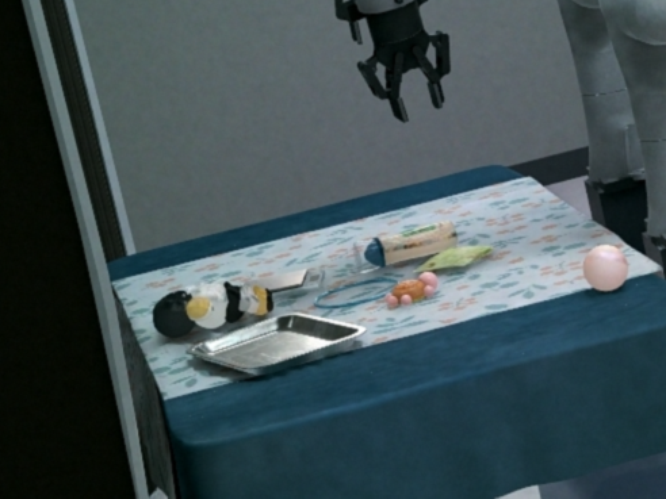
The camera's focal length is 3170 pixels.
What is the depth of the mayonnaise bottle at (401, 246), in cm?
481.5
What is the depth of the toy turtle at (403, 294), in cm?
481.2
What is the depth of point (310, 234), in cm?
522.5
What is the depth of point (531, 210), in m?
5.019
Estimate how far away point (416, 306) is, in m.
4.536
